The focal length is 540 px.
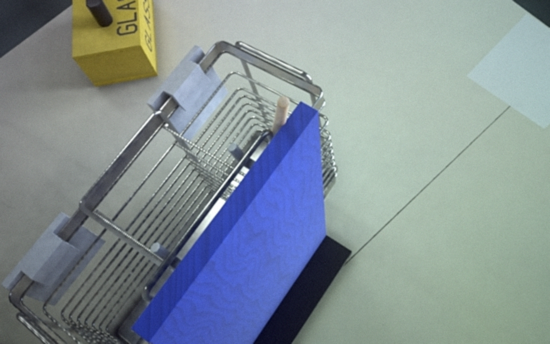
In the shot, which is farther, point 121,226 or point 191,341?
point 121,226

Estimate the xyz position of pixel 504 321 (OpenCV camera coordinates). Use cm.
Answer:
(17.7, 11.6, 41.8)

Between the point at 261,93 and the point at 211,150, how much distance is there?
0.241ft

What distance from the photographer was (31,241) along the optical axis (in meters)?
0.484

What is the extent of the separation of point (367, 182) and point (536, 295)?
0.522 feet

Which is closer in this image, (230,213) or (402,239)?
(230,213)

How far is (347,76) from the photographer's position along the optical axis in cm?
51.3

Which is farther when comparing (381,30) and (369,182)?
(381,30)

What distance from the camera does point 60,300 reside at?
46.1cm

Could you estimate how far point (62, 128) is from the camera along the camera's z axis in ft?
1.722

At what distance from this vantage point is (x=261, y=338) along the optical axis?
1.386ft

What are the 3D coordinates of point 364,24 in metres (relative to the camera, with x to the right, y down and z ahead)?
(0.088, -0.145, 0.533)

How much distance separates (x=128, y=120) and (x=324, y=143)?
23.8 cm

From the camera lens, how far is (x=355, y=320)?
1.412ft

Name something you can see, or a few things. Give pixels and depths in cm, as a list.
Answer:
- blue upright board [250,282]: 31.1 cm
- wire basket [201,215]: 25.7 cm
- wooden chopstick [278,115]: 22.3 cm

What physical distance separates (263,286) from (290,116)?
139mm

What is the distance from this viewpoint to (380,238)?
0.453 m

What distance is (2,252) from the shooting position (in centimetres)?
48.3
